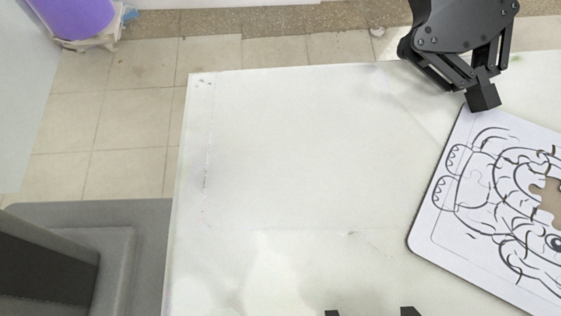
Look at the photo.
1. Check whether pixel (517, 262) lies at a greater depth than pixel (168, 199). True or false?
false
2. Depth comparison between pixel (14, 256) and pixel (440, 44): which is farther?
I'd go with pixel (14, 256).
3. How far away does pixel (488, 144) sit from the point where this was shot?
It's 255 mm away.
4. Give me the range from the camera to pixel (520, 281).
212 mm or so.
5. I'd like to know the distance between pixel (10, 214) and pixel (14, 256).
About 71 mm.
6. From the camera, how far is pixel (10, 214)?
Around 589 mm.
